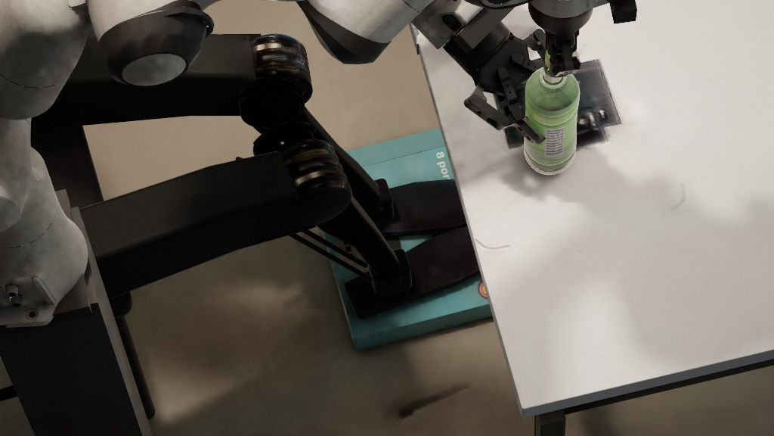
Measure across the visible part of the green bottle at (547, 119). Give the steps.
Real span ~ 6.0 cm
Endpoints: (528, 119), (576, 120)
Span in the image = sqrt((576 - 528)**2 + (120 - 119)**2) = 48 px
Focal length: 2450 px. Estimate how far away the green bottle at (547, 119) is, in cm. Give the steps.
Distance = focal length * real span / span in the image = 2450 * 6.0 / 48 = 306.2 cm
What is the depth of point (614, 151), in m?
3.14
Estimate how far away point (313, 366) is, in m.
3.85
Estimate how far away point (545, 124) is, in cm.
300.4
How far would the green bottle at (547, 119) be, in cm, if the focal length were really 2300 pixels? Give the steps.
Distance = focal length * real span / span in the image = 2300 * 6.0 / 48 = 287.5 cm
